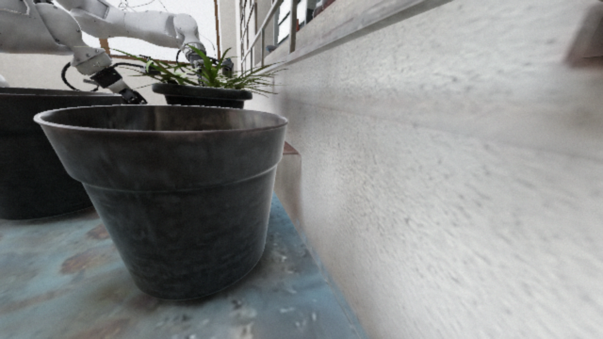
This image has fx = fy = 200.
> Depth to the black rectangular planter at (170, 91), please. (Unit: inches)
Estimated at 14.1 inches.
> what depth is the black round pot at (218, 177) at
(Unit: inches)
Somewhere near 4.5 inches.
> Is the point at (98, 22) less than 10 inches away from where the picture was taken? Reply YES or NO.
NO
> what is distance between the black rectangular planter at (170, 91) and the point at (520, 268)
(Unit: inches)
~19.2 inches
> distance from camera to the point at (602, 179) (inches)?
Depth: 3.9 inches.
